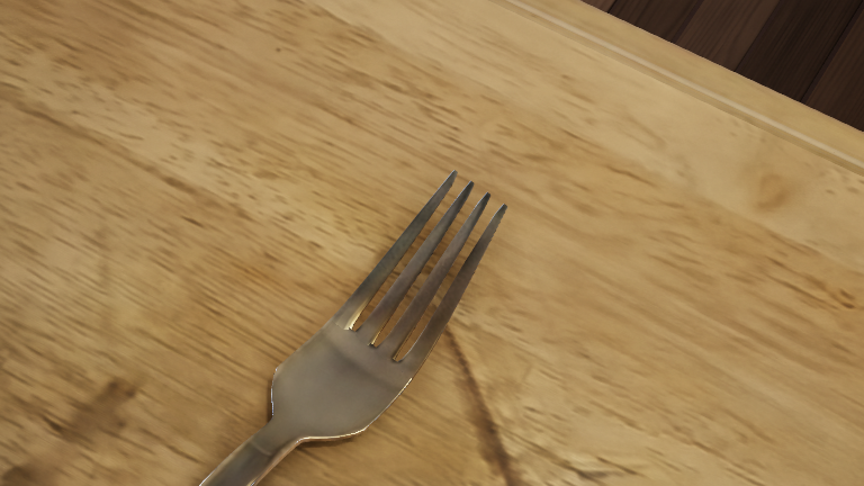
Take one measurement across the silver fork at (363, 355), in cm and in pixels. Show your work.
Actual size ≈ 2.6 cm
Endpoints: (327, 322), (403, 391)
Apparent size = √((403 - 327)² + (391 - 322)²) = 103 px
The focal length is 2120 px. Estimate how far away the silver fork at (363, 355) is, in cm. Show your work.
Depth = focal length · actual size / apparent size = 2120 · 2.6 / 103 = 53.5 cm
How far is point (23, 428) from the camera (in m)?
0.510
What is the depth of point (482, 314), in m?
0.526
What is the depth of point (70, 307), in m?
0.527
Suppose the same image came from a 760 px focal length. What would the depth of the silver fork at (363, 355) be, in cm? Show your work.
Depth = focal length · actual size / apparent size = 760 · 2.6 / 103 = 19.2 cm
